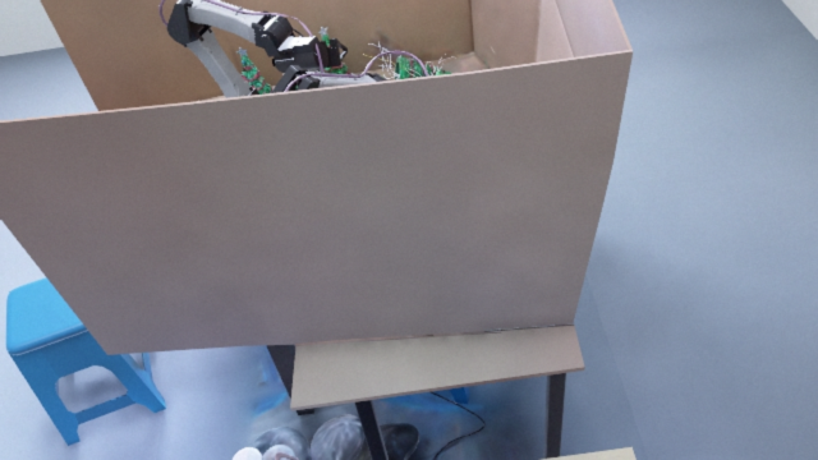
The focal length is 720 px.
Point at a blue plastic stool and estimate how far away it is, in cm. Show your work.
Location: (46, 334)
Edges: (32, 282), (115, 411)
Apparent size = sqrt((115 - 32)**2 + (411 - 282)**2) = 153 px
Actual size ~ 46.9 cm
Depth = focal length * actual size / apparent size = 720 * 46.9 / 153 = 220.7 cm
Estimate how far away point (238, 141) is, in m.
1.143
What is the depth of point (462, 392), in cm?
219.4
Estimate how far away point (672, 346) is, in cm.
228.2
